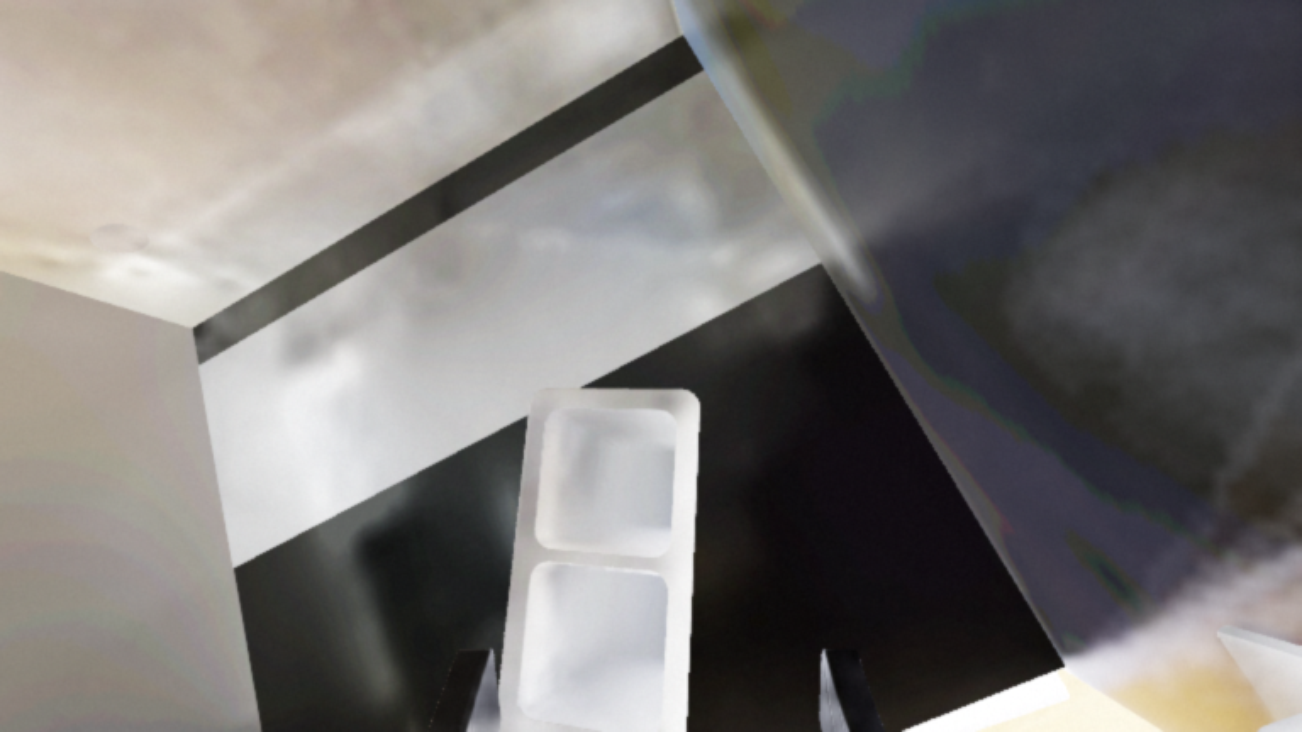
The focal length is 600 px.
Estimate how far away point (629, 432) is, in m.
0.196
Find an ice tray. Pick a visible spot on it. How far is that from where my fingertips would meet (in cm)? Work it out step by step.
Where the fingertips would meet: pixel (660, 657), depth ≈ 13.1 cm
Ice tray: pixel (577, 631), depth ≈ 18.8 cm
Ahead = object depth - fingertip depth = 18.8 - 13.1 = 5.7 cm
Right of the fingertips ≈ -2.5 cm
Down from the fingertips ≈ 2.0 cm
Total distance = sqrt(ahead^2 + right^2 + down^2) = sqrt(5.7^2 + (-2.5)^2 + 2.0^2) = 6.5 cm
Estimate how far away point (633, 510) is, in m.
0.216
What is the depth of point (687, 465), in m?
0.161
